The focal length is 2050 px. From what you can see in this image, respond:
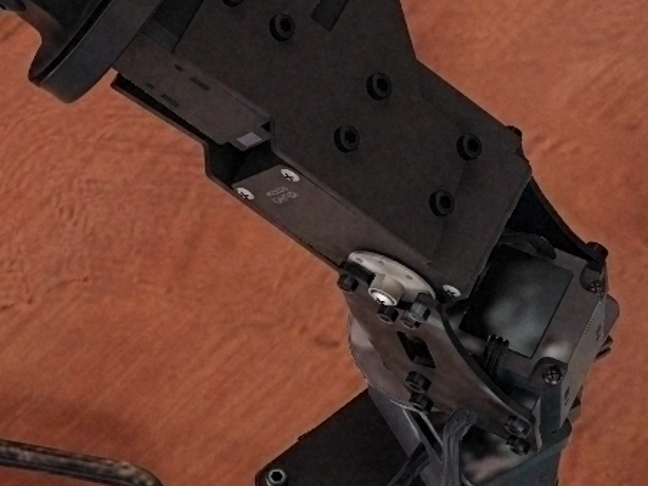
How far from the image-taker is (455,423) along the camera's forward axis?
446 millimetres

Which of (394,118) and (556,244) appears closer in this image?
(394,118)

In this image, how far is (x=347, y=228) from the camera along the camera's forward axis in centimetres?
39.8

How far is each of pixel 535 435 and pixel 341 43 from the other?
10.0 cm

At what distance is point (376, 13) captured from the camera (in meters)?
0.39

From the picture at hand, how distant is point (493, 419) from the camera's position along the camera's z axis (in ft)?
1.44

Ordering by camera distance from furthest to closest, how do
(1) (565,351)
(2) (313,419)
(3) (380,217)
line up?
(2) (313,419) → (1) (565,351) → (3) (380,217)

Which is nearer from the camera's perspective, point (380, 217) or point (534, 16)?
point (380, 217)

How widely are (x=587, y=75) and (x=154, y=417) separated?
19.0 centimetres

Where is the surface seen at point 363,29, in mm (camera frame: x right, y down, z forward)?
(8, -41, 393)

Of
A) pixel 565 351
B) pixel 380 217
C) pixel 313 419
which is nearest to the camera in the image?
pixel 380 217

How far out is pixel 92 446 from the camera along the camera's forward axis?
675 millimetres

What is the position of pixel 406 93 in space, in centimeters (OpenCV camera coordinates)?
(1.6, -2.9, 39.5)

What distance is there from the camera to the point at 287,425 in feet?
2.23

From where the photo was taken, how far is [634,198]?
2.305ft

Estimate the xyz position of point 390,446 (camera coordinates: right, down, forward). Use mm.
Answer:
(16, 50, 503)

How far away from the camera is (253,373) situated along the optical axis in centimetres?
68.3

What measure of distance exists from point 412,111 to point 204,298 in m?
0.30

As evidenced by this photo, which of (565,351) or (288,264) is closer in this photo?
(565,351)

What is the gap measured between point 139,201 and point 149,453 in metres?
0.09

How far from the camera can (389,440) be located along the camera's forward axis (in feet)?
1.65

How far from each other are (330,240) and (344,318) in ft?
0.92

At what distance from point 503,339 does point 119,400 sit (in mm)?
273
